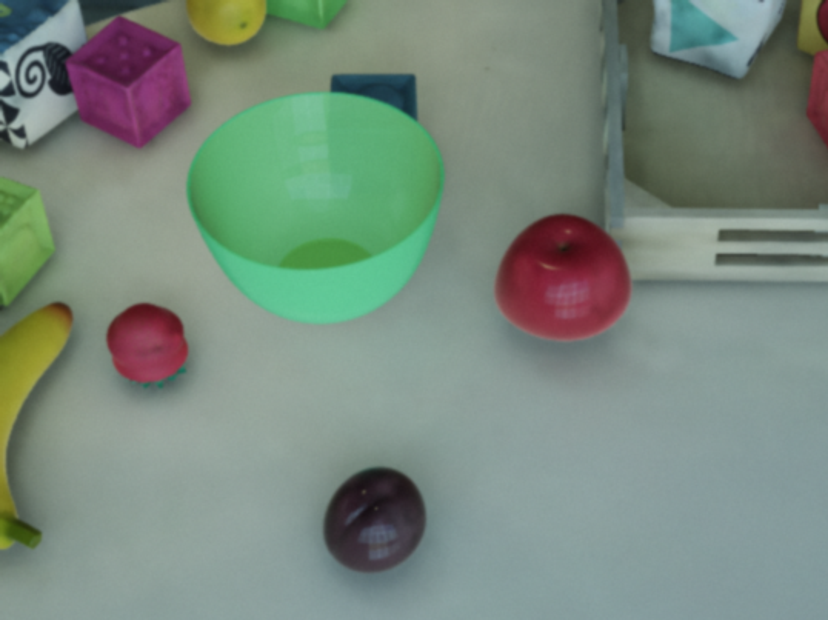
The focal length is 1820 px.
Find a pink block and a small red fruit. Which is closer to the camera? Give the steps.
Pink block: pixel (145, 93), depth ≈ 119.5 cm
Small red fruit: pixel (136, 331), depth ≈ 104.8 cm
Compare the depths: 104.8 < 119.5
Answer: small red fruit
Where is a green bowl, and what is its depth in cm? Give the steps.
Location: (314, 179)
Edges: (192, 163), (429, 241)
Apparent span = √((429 − 192)² + (241 − 163)²) = 250 px
True span ≈ 15.4 cm
Depth = focal length × true span ÷ apparent span = 1820 × 15.4 ÷ 250 = 112.1 cm
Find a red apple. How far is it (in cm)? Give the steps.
Location: (568, 293)
Edges: (506, 250), (626, 310)
Apparent span = √((626 − 506)² + (310 − 250)²) = 134 px
True span ≈ 7.8 cm
Depth = focal length × true span ÷ apparent span = 1820 × 7.8 ÷ 134 = 105.9 cm
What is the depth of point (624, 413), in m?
1.06
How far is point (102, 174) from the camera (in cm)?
119.8
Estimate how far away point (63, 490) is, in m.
1.03
